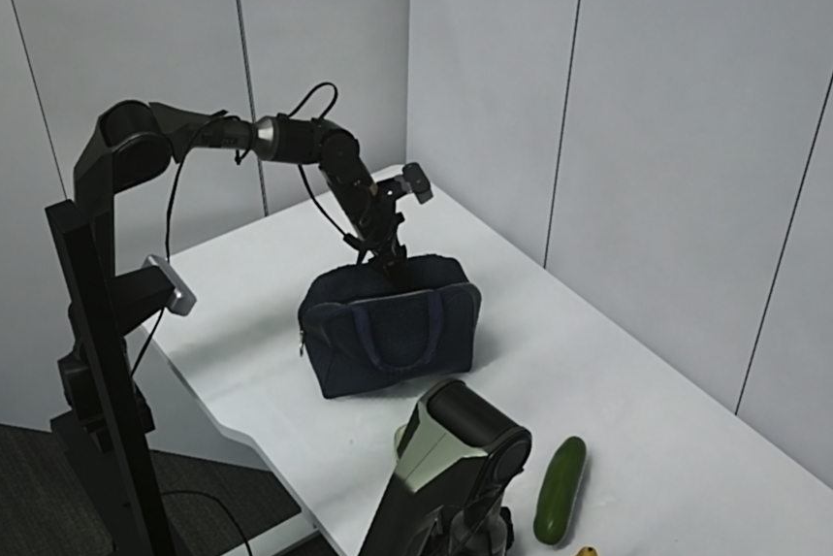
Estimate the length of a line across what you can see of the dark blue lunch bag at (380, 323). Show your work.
Physical size ~ 26.3 cm
Endpoints: (299, 339), (480, 305)
Apparent size = sqrt((480 - 299)**2 + (339 - 305)**2) = 184 px
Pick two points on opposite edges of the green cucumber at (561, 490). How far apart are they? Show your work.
Physical size ~ 4.7 cm
Endpoints: (541, 485), (576, 494)
Apparent size = sqrt((576 - 541)**2 + (494 - 485)**2) = 36 px
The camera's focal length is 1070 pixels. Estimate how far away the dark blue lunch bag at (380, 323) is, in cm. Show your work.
Depth = focal length * physical size / apparent size = 1070 * 26.3 / 184 = 152.9 cm
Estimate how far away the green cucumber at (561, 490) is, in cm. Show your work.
Depth = focal length * physical size / apparent size = 1070 * 4.7 / 36 = 139.7 cm
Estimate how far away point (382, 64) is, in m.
1.88
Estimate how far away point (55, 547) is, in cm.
228.2
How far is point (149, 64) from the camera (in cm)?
176.6
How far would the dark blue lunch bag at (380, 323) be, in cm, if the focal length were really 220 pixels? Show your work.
Depth = focal length * physical size / apparent size = 220 * 26.3 / 184 = 31.4 cm
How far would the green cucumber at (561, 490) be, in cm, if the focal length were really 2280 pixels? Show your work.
Depth = focal length * physical size / apparent size = 2280 * 4.7 / 36 = 297.7 cm
